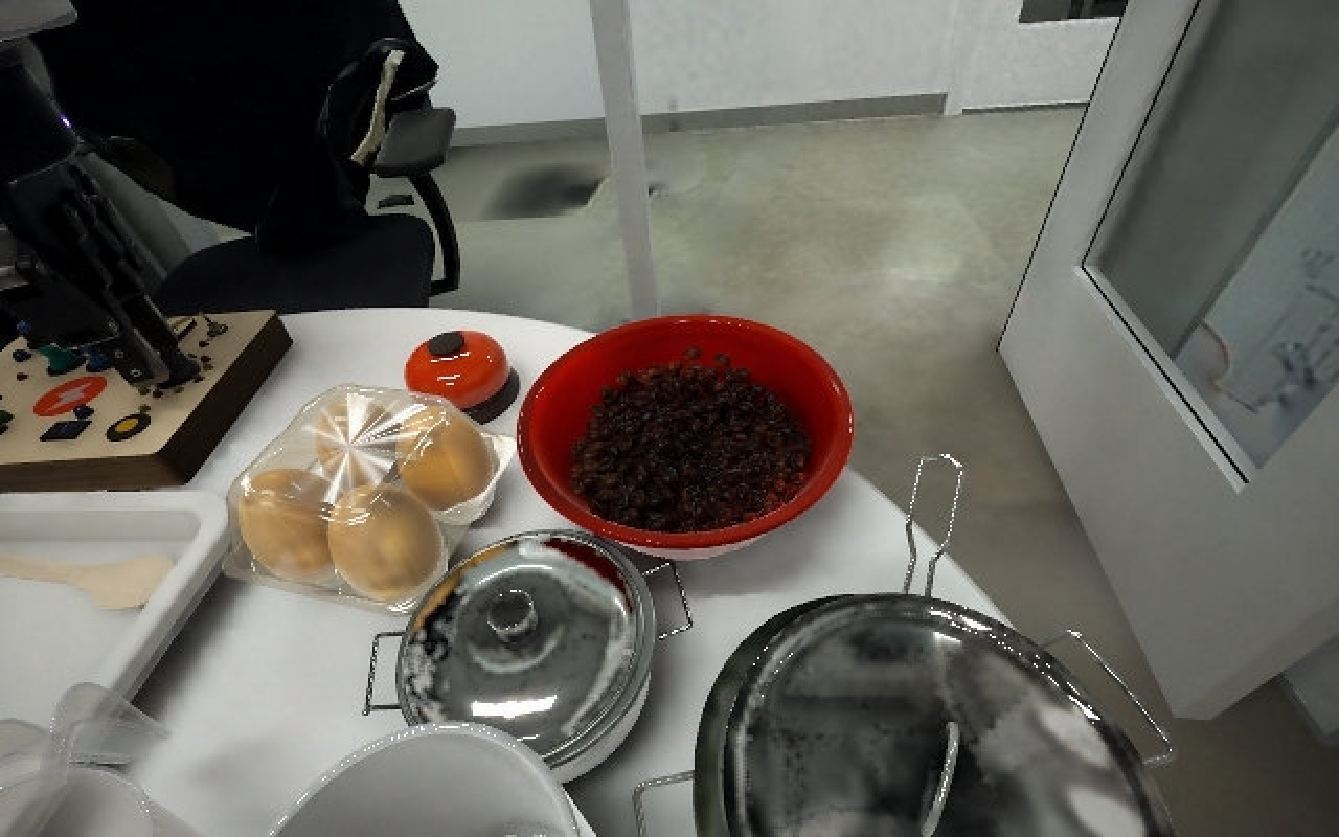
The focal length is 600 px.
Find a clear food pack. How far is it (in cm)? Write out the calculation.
Pixel: (400, 480)
Edge pixels: (338, 604), (392, 389)
Size in the image = sqrt((392 - 338)^2 + (604 - 389)^2) = 222 px
Physical size: about 10.2 cm
Distance = focal length * physical size / size in the image = 600 * 10.2 / 222 = 27.6 cm
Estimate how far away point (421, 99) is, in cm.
111.3
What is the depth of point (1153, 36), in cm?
94.6
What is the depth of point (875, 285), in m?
1.78
